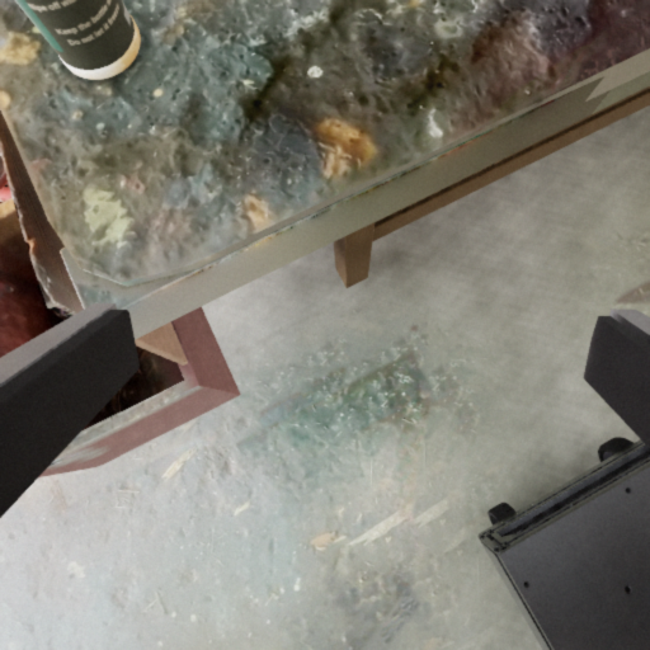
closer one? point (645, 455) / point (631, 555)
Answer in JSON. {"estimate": "point (631, 555)"}
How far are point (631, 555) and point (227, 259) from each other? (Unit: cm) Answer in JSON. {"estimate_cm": 83.8}
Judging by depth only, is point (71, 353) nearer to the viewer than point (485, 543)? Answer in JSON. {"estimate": true}
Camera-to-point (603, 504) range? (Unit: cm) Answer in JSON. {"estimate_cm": 77.3}
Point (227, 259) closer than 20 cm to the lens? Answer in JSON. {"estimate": false}
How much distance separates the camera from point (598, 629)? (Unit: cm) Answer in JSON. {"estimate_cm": 73.5}
